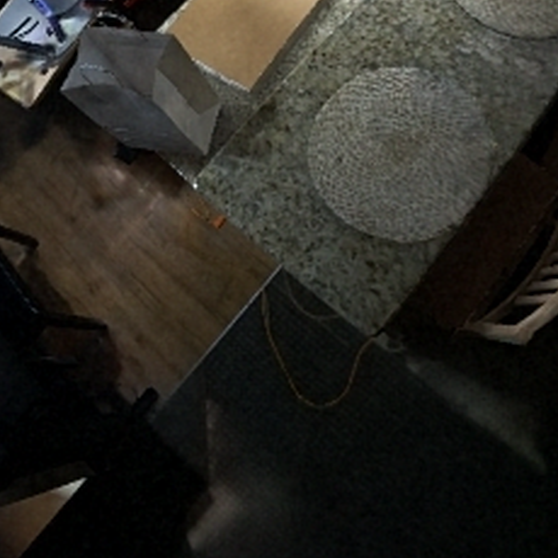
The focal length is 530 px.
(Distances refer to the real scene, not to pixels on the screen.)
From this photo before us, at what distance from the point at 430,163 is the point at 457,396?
1140mm

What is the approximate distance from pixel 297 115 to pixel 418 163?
27.8cm

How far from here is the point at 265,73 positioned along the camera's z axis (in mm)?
1215

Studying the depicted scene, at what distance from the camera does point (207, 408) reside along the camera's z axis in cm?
205.3

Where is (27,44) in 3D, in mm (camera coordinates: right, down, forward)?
(-830, -704, 1464)

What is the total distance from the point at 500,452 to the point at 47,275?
6.609 feet

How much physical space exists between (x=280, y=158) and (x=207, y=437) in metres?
1.330

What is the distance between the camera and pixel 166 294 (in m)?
2.143

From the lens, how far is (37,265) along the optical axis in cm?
229.4

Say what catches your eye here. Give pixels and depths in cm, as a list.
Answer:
- paper bag [146, 73]: 117.1 cm
- round woven placemat [425, 149]: 101.6 cm

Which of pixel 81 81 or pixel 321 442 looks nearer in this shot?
pixel 81 81

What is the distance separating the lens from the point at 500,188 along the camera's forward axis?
1273mm

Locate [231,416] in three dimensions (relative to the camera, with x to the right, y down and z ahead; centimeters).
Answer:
(-18.8, 53.4, 203.0)

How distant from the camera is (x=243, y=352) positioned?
2049mm

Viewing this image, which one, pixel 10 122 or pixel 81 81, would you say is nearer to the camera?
pixel 81 81

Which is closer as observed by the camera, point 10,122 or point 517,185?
point 517,185

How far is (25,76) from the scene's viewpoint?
1.474 m

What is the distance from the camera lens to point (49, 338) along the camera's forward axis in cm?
223.6
